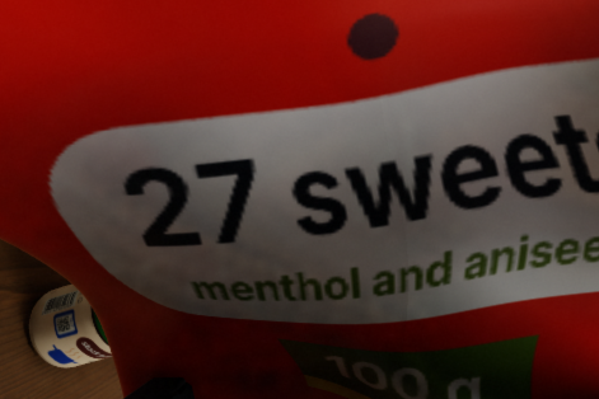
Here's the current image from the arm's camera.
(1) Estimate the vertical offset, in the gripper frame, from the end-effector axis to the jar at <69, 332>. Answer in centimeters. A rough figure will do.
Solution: Down: 16 centimeters.
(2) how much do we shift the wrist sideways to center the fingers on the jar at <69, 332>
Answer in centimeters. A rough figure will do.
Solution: Left: 23 centimeters.
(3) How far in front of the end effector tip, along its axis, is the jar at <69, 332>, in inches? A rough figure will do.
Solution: ~7 inches.
